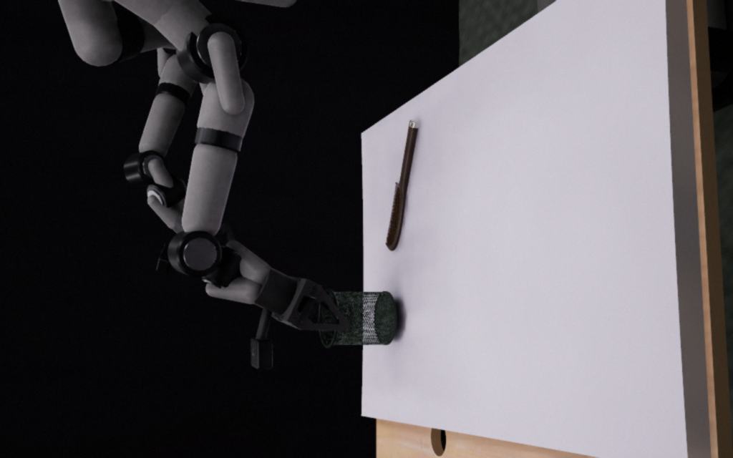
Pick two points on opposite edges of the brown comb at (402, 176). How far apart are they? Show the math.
Physical size ≈ 21.3 cm
Edge pixels: (391, 251), (412, 119)
Size in the image = sqrt((412 - 391)^2 + (251 - 119)^2) = 134 px
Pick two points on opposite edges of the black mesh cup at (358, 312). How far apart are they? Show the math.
Physical size ≈ 8.2 cm
Edge pixels: (357, 344), (359, 292)
Size in the image = sqrt((359 - 357)^2 + (344 - 292)^2) = 52 px
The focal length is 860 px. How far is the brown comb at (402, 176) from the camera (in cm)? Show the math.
Distance from the camera = focal length * physical size / size in the image = 860 * 21.3 / 134 = 136.7 cm
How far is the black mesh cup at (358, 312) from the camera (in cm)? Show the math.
Distance from the camera = focal length * physical size / size in the image = 860 * 8.2 / 52 = 135.6 cm
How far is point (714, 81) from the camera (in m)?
1.405
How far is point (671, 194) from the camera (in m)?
0.767
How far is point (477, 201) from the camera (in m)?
1.122
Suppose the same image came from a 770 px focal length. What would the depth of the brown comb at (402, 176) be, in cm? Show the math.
Distance from the camera = focal length * physical size / size in the image = 770 * 21.3 / 134 = 122.4 cm
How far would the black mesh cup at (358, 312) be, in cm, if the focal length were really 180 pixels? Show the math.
Distance from the camera = focal length * physical size / size in the image = 180 * 8.2 / 52 = 28.4 cm
